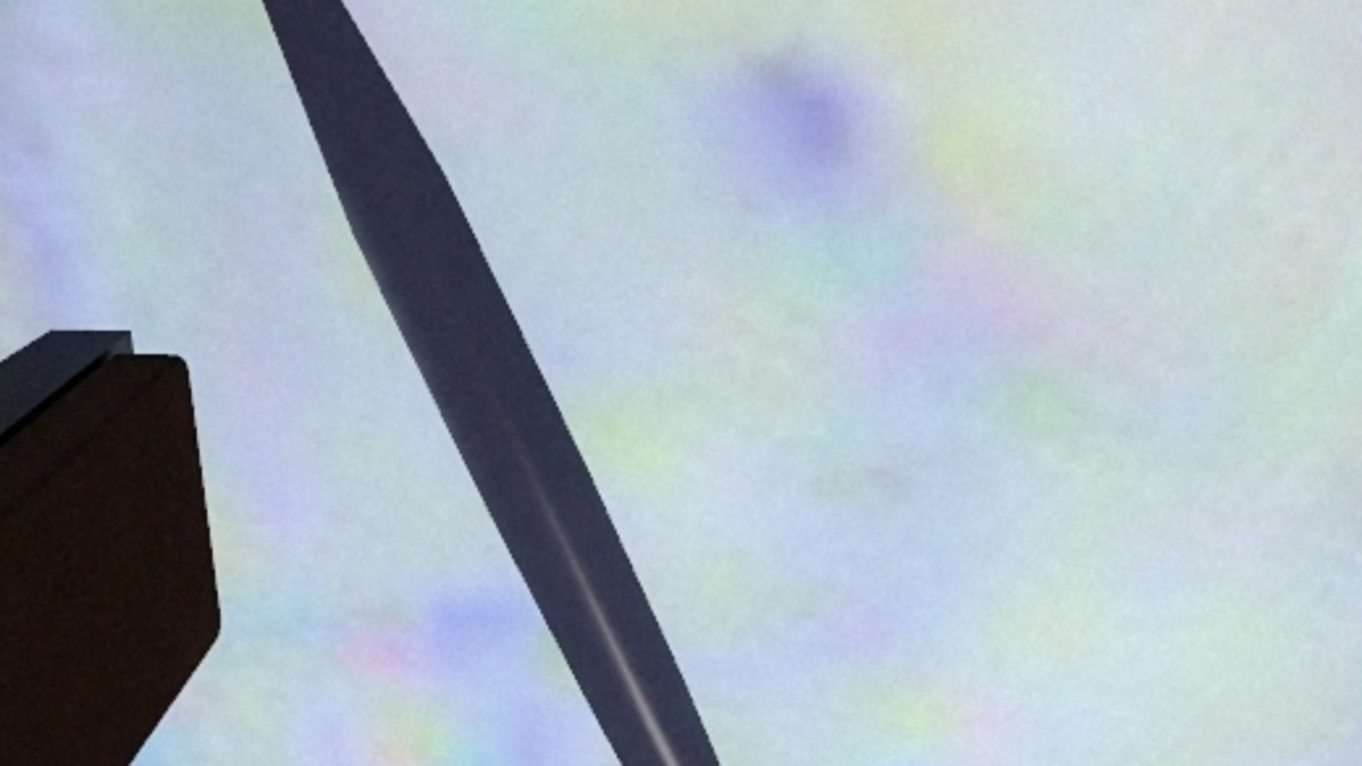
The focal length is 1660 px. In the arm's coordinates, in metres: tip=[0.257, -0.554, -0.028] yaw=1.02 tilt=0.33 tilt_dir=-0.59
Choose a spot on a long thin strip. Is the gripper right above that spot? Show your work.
Long thin strip: at (473, 389)
Where the gripper would land: (816, 312)
Error right in the image ≈ -0.018 m
Error up in the image ≈ -0.001 m
Image right, in the arm's axes = (cos(yaw), sin(yaw)) = (cos(1.02), sin(1.02)) = (0.523, 0.852)
Image up, in the arm's axes = (-sin(yaw), cos(yaw)) = (-0.852, 0.523)
Move = error right × image right + error up × image up = -0.018 × (0.523, 0.852) + (-0.001) × (-0.852, 0.523) = (-0.009, -0.016) m
New position = tip + move = (0.257, -0.554) + (-0.009, -0.016) = (0.248, -0.570) m
Length of the move = √((-0.009)² + (-0.016)²) = 0.018 m
Lined up (within 0.02 m)? 0.018 < 0.02, so yes
